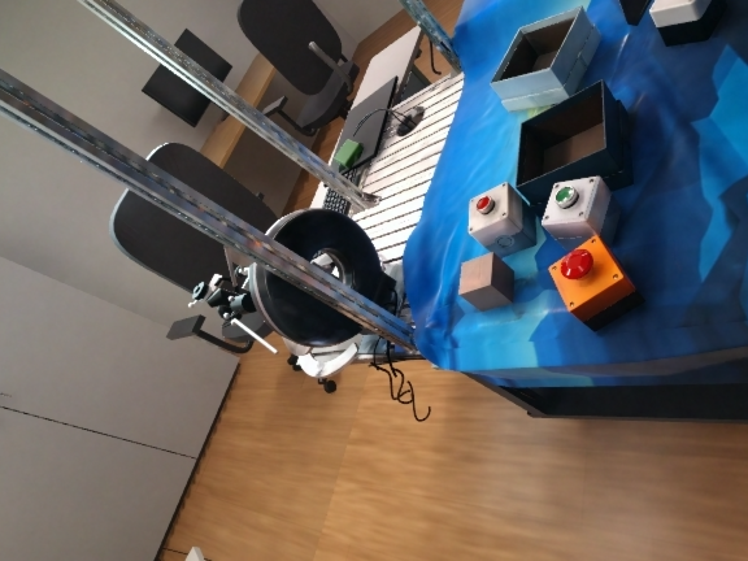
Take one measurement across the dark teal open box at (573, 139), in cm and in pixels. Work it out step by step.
Actual size ≈ 15.9 cm
Edge pixels: (517, 162), (620, 121)
Apparent size = √((620 − 517)² + (162 − 121)²) = 111 px
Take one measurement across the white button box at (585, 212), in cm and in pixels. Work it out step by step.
Actual size ≈ 10.6 cm
Edge pixels: (544, 214), (620, 211)
Apparent size = √((620 − 544)² + (214 − 211)²) = 76 px
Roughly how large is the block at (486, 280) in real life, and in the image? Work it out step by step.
Actual size ≈ 8.7 cm
Edge pixels: (486, 254), (486, 310)
Apparent size = 310 − 254 = 56 px
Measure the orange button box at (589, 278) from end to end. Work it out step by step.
Actual size ≈ 10.1 cm
Edge pixels: (572, 252), (616, 319)
Apparent size = √((616 − 572)² + (319 − 252)²) = 80 px
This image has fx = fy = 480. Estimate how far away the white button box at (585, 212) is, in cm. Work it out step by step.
Distance from the camera = focal length × actual size / apparent size = 480 × 10.6 / 76 = 66.9 cm
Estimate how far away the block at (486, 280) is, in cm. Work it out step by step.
Distance from the camera = focal length × actual size / apparent size = 480 × 8.7 / 56 = 74.6 cm
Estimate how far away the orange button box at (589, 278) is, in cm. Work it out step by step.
Distance from the camera = focal length × actual size / apparent size = 480 × 10.1 / 80 = 60.6 cm
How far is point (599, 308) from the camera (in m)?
0.568
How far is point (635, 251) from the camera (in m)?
0.619
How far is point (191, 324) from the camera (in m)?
1.790
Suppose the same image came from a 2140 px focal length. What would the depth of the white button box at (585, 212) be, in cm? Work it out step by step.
Distance from the camera = focal length × actual size / apparent size = 2140 × 10.6 / 76 = 298.5 cm
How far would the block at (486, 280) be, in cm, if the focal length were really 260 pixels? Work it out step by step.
Distance from the camera = focal length × actual size / apparent size = 260 × 8.7 / 56 = 40.4 cm
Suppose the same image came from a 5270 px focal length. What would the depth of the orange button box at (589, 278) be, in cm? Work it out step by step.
Distance from the camera = focal length × actual size / apparent size = 5270 × 10.1 / 80 = 665.3 cm
